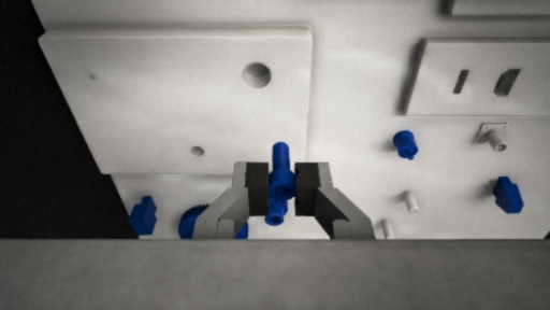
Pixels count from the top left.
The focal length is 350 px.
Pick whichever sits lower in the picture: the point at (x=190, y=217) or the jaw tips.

The point at (x=190, y=217).

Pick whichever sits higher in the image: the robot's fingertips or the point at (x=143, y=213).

The robot's fingertips.

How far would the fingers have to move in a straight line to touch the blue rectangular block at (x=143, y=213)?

Roughly 16.7 centimeters.

